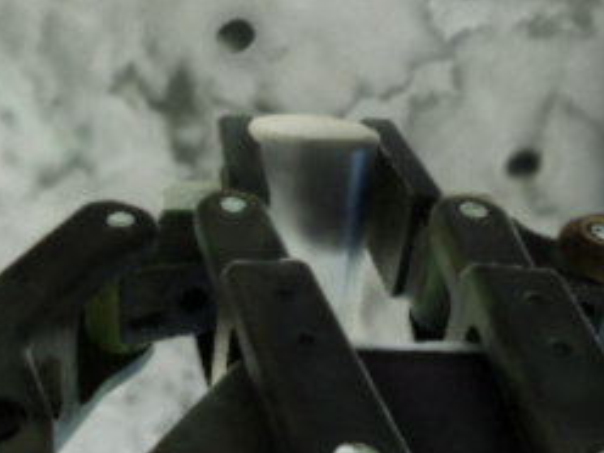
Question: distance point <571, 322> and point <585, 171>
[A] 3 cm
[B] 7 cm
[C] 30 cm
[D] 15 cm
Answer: [D]

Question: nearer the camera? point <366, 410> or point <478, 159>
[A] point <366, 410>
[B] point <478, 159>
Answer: [A]

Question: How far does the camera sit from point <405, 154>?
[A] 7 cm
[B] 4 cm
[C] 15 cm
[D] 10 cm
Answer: [C]

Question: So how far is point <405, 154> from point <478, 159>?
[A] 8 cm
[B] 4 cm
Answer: [A]

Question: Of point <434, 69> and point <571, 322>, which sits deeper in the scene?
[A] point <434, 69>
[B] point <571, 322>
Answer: [A]

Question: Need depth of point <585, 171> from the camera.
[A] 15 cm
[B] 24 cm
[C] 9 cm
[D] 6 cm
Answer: [B]

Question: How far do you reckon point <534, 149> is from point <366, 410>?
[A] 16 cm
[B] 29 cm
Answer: [A]

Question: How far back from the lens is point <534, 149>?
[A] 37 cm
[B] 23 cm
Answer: [B]

